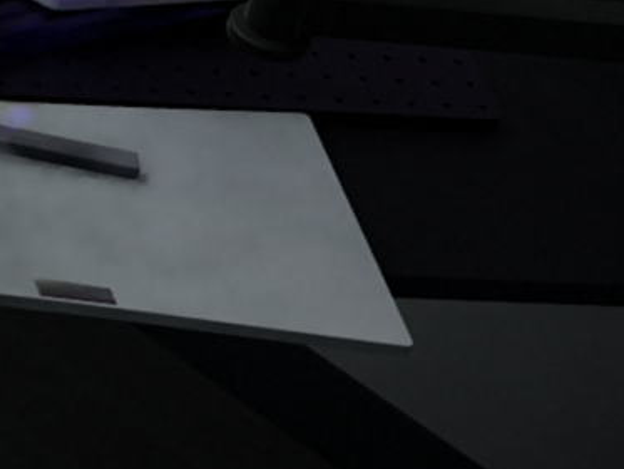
Distance between point (275, 324) and the board seen at (9, 210) please
Reply in plain English.

Best guess: 0.17 metres.

Which one is deeper in the image, point (49, 74) or point (275, 402)? Reply in plain English.

Probably point (275, 402).

Less than 2 metres from the camera: is that where the board seen at (9, 210) is? Answer yes or no.

No

Need depth of point (347, 144) from the camera. Reply in plain English.

Point (347, 144) sits about 2.92 metres away.

i need the depth for point (69, 154)
Reply in plain English.

The depth is 2.79 metres.

distance from camera to point (491, 119)? Reply in plain English.

Around 2.97 metres.

What distance is point (230, 315) from the camera at? Reply in plain English.

Roughly 2.72 metres.

